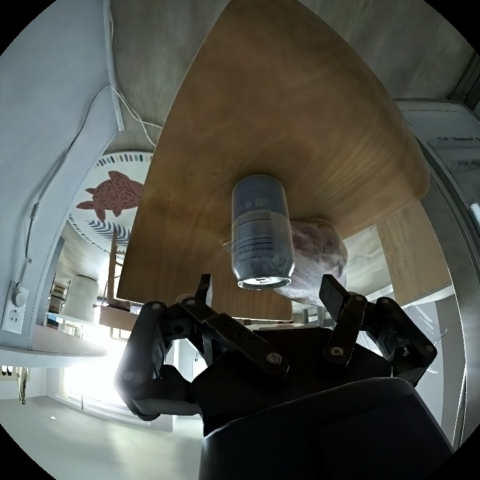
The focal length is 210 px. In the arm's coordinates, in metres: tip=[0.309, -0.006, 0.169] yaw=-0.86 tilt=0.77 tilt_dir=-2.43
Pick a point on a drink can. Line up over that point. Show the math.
Drink can: at (270, 219)
Going straight down, the gripper lands at: (259, 180)
Offset right in the picture: about 0.009 m
Offset up in the picture: about -0.004 m
Picture right, in the arm's axes = (cos(yaw), sin(yaw)) = (cos(-0.86), sin(-0.86)) = (0.652, -0.758)
Picture up, in the arm's axes = (-sin(yaw), cos(yaw)) = (0.758, 0.652)
Move = offset right * picture right + offset up * picture up = 0.009 * (0.652, -0.758) + (-0.004) * (0.758, 0.652) = (0.003, -0.009) m
Target = tip + move = (0.309, -0.006) + (0.003, -0.009) = (0.312, -0.015) m
Length of the move = sqrt(0.003^2 + (-0.009)^2) = 0.009 m
Lined up before moving (within 0.02 m)? 0.009 < 0.02, so yes
